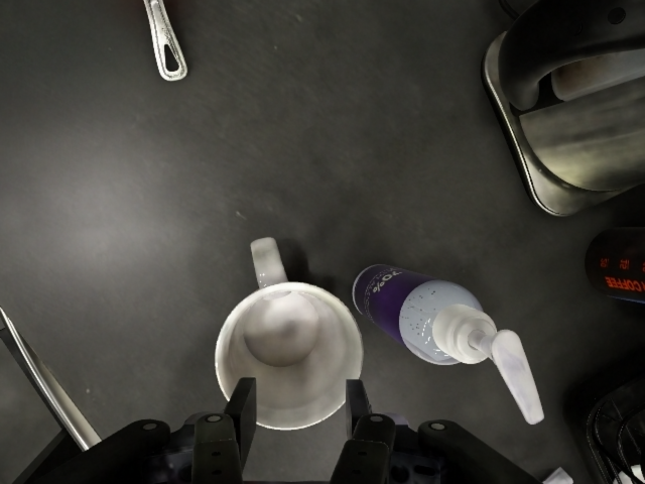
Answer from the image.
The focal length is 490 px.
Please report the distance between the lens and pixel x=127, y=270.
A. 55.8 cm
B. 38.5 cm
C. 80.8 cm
B. 38.5 cm

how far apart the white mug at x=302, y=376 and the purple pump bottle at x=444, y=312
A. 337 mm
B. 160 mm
B. 160 mm

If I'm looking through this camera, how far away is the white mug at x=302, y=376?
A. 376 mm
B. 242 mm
A. 376 mm

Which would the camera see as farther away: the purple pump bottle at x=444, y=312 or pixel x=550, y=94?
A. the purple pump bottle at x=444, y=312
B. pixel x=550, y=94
B. pixel x=550, y=94

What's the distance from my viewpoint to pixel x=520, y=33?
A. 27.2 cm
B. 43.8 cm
A. 27.2 cm

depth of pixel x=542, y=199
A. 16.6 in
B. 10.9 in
A. 16.6 in

